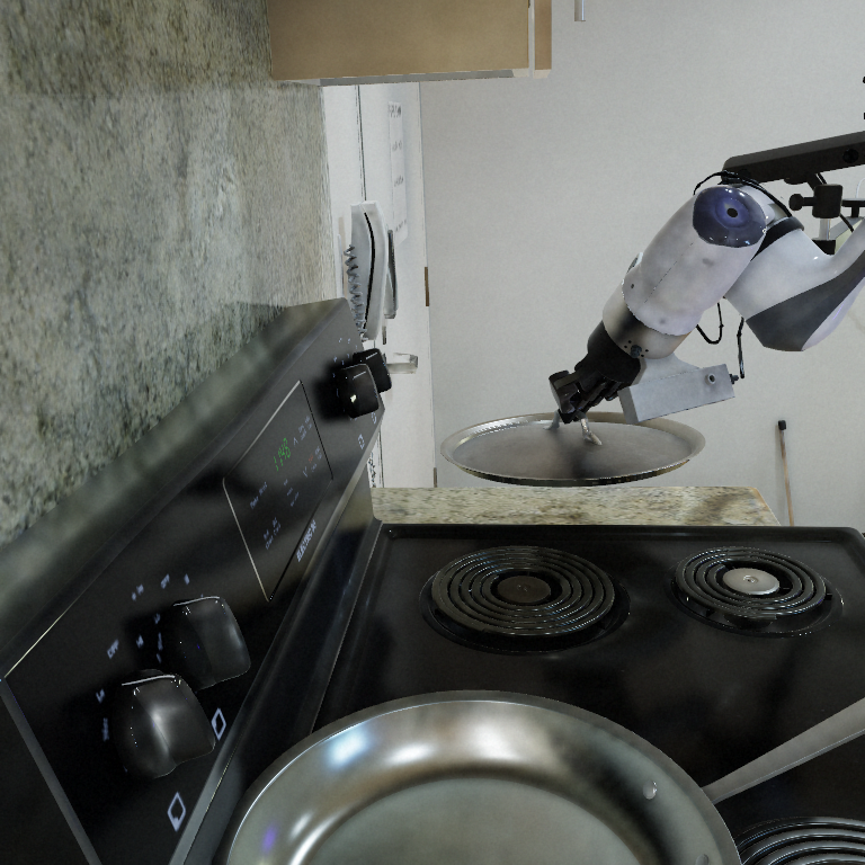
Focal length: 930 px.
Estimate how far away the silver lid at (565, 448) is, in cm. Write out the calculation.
Actual span: about 31.3 cm
Endpoints: (440, 448), (703, 448)
Span in the image = 703 - 440 = 263 px
Distance = focal length * actual span / span in the image = 930 * 31.3 / 263 = 110.7 cm
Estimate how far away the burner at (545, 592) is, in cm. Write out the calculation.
Actual span: about 18.7 cm
Endpoints: (431, 592), (613, 592)
Span in the image = 613 - 431 = 182 px
Distance = focal length * actual span / span in the image = 930 * 18.7 / 182 = 95.6 cm
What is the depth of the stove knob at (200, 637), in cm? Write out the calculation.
Actual span: about 5.0 cm
Endpoints: (187, 599), (217, 682)
Span in the image = sqrt((217 - 187)^2 + (682 - 599)^2) = 88 px
Distance = focal length * actual span / span in the image = 930 * 5.0 / 88 = 52.8 cm
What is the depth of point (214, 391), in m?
0.74
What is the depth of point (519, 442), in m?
1.13
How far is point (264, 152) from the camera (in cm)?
97.2
